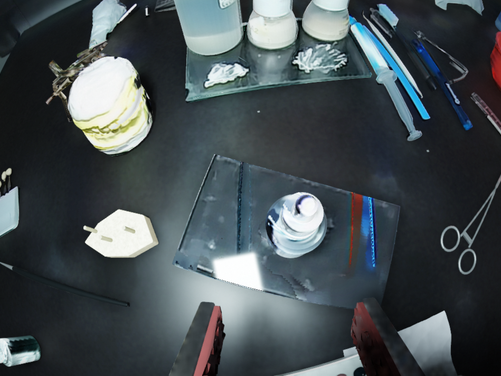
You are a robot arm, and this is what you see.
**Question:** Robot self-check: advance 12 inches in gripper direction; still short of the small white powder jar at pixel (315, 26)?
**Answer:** no

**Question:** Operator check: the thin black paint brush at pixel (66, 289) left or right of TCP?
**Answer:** left

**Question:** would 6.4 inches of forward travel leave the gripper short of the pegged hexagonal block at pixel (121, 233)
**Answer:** no

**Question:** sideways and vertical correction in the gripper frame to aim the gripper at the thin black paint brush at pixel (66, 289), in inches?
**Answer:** left by 6.8 inches, down by 1.9 inches

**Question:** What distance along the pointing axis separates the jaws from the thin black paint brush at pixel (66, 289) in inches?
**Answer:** 2.4 inches

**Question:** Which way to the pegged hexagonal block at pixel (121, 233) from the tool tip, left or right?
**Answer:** left

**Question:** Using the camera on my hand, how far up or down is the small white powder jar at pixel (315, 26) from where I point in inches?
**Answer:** up by 7.0 inches

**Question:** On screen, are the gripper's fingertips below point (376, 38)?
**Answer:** yes

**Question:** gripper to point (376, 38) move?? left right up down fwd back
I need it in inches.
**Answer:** right by 4.6 inches, up by 7.2 inches, forward by 7.8 inches

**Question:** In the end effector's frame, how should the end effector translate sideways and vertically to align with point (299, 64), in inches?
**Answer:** right by 0.8 inches, up by 5.3 inches

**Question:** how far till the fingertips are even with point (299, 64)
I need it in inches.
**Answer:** 6.6 inches

